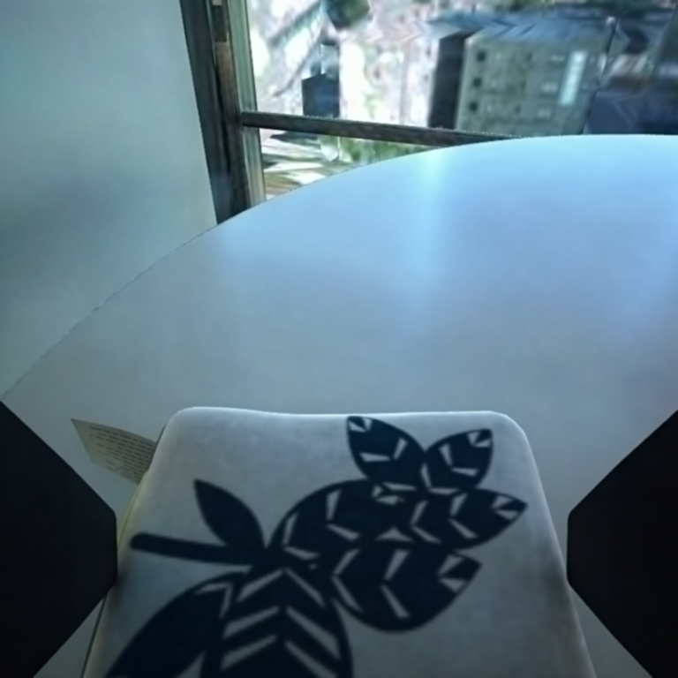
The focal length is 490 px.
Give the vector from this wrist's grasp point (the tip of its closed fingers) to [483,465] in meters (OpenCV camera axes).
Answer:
(0.027, -0.009, 0.013)

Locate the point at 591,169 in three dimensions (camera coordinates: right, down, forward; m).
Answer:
(0.227, -0.152, 0.444)

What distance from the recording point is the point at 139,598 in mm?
78

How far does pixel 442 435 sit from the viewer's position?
0.101 metres

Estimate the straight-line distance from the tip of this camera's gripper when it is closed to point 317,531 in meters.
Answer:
0.006

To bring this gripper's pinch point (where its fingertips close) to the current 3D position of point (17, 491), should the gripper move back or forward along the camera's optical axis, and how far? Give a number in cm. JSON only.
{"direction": "back", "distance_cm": 2.5}

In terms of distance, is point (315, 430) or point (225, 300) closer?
point (315, 430)

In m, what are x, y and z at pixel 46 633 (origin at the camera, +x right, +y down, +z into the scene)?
(-0.037, 0.037, 0.062)

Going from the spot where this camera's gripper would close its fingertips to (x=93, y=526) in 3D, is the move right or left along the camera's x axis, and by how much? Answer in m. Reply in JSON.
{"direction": "left", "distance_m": 0.037}

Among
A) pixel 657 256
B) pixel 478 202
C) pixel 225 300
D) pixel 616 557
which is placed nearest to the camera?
pixel 616 557

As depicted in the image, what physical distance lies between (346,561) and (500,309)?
22.2cm

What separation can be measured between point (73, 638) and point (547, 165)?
47.7 cm

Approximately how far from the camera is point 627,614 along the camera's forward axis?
0.213 feet

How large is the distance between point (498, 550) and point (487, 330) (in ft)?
0.628

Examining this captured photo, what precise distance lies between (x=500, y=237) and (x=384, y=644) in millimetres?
312

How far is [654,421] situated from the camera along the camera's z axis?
21.3cm

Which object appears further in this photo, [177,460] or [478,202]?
[478,202]

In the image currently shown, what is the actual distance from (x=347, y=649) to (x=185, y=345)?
202 mm

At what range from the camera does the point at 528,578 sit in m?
0.079

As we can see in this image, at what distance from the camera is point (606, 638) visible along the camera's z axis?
0.147 m

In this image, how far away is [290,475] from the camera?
94 millimetres

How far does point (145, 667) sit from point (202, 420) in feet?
0.146

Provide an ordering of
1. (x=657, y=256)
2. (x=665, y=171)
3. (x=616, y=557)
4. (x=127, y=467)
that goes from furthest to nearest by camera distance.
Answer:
(x=665, y=171), (x=657, y=256), (x=127, y=467), (x=616, y=557)

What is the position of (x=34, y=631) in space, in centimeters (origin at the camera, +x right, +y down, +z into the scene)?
(-3.7, 3.6, 6.0)

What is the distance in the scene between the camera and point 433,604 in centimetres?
7.6

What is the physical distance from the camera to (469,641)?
0.237 ft

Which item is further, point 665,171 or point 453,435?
point 665,171
